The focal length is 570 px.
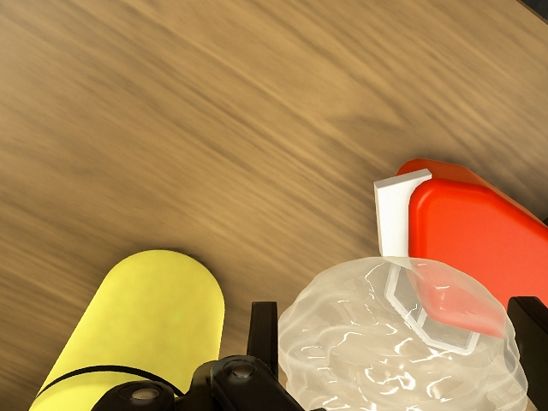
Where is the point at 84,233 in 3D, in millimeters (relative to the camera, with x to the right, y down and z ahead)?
(-111, 16, 340)

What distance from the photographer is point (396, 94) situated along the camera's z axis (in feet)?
1.024

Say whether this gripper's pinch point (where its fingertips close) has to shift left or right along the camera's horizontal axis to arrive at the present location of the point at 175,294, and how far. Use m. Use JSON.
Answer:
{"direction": "left", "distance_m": 0.083}

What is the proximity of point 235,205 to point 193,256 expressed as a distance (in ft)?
0.136

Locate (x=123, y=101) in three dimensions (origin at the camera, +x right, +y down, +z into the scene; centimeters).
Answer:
(-8.1, -5.6, 31.3)

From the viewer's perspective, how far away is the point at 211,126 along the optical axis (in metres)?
0.318

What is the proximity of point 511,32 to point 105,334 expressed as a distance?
25.5 centimetres

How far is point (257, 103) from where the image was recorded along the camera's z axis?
1.029 ft

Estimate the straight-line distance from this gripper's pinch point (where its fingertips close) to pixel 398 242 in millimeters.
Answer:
135

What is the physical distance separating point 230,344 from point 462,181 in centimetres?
17.9

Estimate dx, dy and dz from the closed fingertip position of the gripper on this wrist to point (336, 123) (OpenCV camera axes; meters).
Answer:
(0.002, -0.079, 0.152)

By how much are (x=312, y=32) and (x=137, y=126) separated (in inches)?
4.24

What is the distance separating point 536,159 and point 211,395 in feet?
0.897

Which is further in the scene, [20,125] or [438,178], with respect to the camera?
[20,125]

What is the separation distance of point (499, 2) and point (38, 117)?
254 millimetres

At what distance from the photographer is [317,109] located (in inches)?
12.39

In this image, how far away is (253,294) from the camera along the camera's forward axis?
0.354m

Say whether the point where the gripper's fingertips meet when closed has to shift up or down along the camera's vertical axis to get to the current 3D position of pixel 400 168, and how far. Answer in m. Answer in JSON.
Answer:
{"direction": "up", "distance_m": 0.054}

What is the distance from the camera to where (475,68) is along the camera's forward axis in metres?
0.308

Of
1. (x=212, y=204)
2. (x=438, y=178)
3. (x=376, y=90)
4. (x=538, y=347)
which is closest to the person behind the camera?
(x=538, y=347)

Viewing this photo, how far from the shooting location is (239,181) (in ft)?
1.079

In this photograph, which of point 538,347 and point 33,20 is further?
point 33,20

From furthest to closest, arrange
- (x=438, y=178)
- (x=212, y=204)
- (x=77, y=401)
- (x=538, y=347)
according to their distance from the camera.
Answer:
(x=212, y=204) > (x=438, y=178) > (x=77, y=401) > (x=538, y=347)

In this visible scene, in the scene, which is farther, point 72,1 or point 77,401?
point 72,1

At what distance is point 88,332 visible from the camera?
26.3cm

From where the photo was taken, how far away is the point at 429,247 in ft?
0.948

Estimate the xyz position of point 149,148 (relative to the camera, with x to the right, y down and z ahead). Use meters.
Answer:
(-0.070, -0.032, 0.322)
